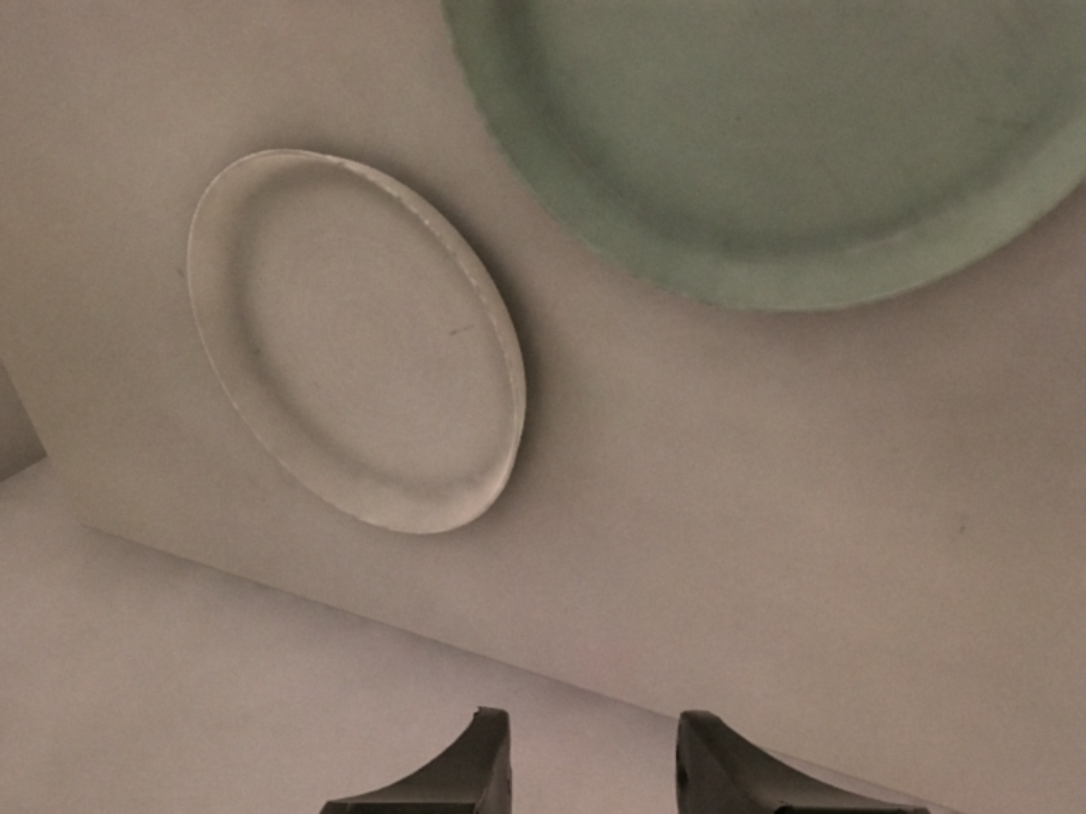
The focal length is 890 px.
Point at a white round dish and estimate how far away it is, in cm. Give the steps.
Location: (398, 354)
Endpoints: (230, 165), (487, 507)
Size in the image = √((487 - 230)² + (507 - 165)²) = 428 px
Real size ≈ 18.5 cm
Distance = focal length × real size / size in the image = 890 × 18.5 / 428 = 38.5 cm
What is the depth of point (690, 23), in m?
0.243
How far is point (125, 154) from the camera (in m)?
0.437
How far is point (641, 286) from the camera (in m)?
0.323
